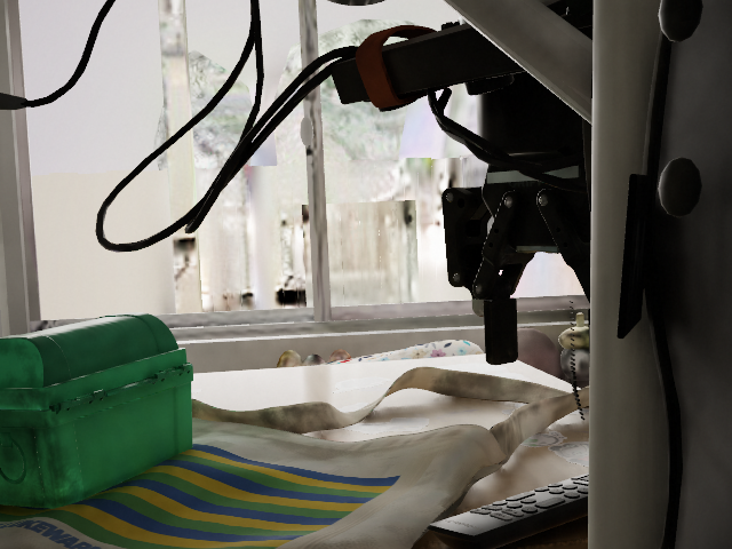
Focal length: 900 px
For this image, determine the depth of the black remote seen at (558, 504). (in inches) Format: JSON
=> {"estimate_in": 19.2}
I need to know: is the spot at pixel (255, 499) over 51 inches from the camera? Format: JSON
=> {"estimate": false}
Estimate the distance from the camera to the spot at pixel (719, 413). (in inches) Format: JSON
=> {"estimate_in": 6.0}
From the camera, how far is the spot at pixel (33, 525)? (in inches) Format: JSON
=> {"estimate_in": 19.4}
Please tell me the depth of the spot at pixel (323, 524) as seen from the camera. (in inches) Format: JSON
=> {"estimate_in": 19.8}
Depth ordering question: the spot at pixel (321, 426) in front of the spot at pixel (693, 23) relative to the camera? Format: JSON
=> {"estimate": false}
